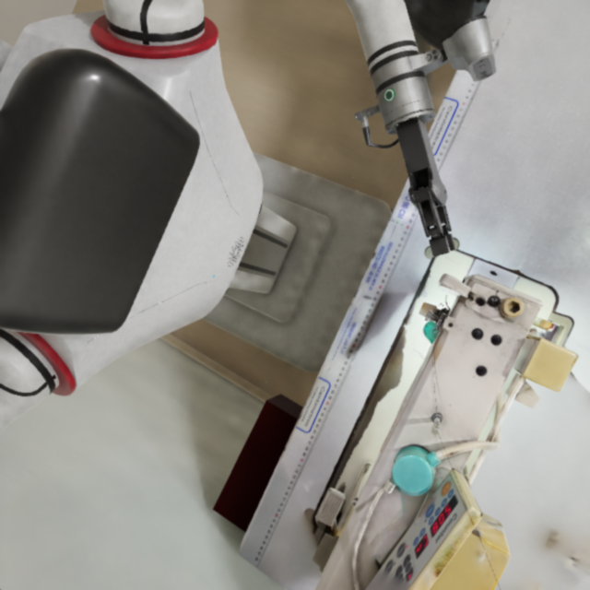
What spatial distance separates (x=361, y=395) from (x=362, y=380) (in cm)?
2.3

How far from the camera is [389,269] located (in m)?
0.76

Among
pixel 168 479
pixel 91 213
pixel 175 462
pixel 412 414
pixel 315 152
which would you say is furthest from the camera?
pixel 315 152

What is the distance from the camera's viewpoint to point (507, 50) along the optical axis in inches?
28.67

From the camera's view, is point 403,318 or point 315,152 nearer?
point 403,318

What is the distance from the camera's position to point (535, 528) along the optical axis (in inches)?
27.05

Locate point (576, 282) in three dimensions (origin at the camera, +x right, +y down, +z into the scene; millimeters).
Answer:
(388, -17, 687)

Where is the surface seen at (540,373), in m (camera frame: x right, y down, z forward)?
(0.237, 0.076, 0.481)

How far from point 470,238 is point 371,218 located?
0.56 m

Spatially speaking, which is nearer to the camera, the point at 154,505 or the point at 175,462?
the point at 154,505

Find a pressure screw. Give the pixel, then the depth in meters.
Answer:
(507, 305), 0.485 meters

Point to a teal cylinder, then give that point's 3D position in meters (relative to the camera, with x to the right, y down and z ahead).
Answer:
(412, 478), at (0.117, 0.183, 0.495)

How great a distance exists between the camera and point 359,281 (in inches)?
51.19

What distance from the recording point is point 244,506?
845 mm

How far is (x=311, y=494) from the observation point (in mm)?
780

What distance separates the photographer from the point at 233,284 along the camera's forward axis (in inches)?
42.49

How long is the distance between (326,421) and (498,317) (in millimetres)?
358

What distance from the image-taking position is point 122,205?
323 mm

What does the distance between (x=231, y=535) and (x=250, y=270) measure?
1.767 ft
